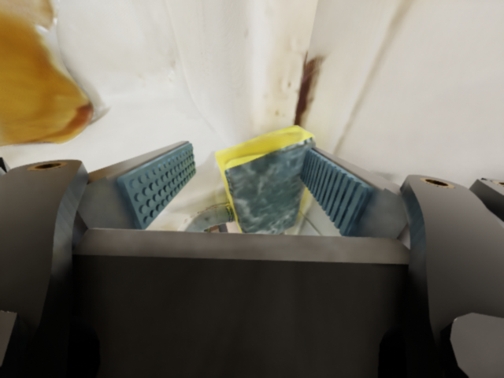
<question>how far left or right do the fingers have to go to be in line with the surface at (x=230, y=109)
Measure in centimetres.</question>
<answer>Left by 1.6 cm</answer>
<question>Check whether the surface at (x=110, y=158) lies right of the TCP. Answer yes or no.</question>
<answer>No</answer>
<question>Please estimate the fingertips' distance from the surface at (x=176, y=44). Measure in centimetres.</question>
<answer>26.0 cm</answer>
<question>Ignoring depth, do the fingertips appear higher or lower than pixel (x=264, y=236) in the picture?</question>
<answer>Higher</answer>
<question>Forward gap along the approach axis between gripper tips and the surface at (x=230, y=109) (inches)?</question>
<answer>1.2 in</answer>
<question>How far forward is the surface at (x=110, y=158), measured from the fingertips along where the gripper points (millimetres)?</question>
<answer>55 mm</answer>
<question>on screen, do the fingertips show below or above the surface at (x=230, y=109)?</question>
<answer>Below</answer>
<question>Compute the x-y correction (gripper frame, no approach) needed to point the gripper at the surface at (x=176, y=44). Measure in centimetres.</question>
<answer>Left by 11.5 cm, up by 12.4 cm</answer>
